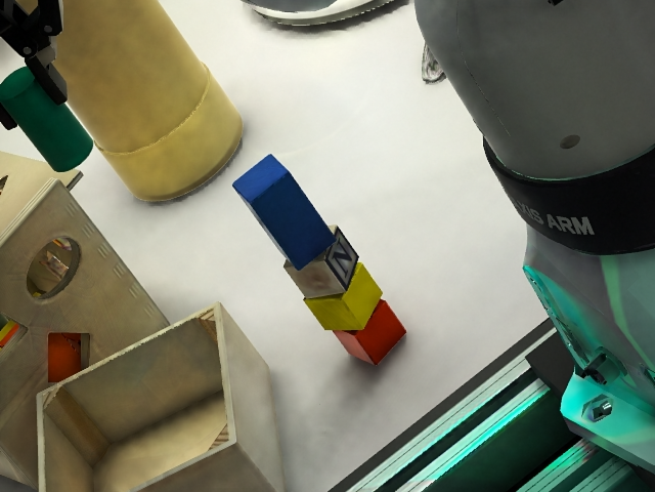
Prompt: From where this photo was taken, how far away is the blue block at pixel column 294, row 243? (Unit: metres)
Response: 1.48

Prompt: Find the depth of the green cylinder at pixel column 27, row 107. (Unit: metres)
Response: 1.50

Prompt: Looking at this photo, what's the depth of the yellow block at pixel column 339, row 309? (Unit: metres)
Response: 1.51

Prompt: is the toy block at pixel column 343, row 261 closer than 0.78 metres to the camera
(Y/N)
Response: N

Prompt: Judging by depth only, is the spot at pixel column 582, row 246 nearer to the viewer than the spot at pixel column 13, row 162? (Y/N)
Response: Y

